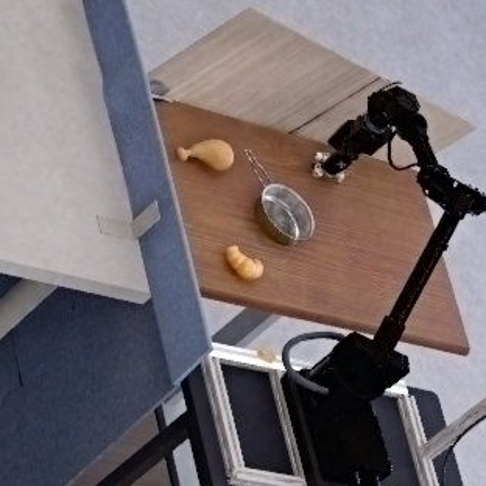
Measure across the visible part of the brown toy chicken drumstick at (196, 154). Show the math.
Real size ≈ 8.8 cm
Edges: (176, 154), (233, 154)
Size in the image = 233 - 176 = 57 px
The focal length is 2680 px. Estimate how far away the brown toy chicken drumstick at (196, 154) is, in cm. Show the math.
Distance = focal length * real size / size in the image = 2680 * 8.8 / 57 = 413.8 cm
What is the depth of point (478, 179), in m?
5.817
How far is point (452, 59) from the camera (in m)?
5.996
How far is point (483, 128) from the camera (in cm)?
593.6
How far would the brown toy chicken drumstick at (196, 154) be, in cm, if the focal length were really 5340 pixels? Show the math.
Distance = focal length * real size / size in the image = 5340 * 8.8 / 57 = 824.4 cm
